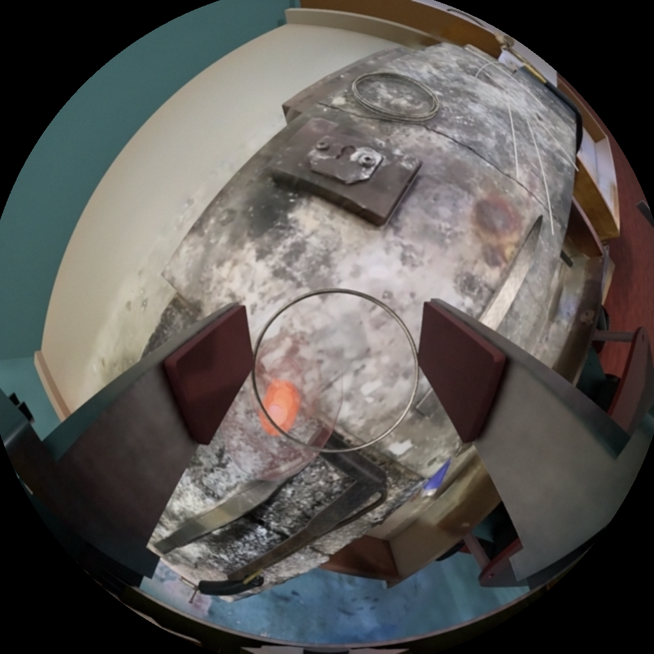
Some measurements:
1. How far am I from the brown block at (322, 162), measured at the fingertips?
8.5 centimetres.
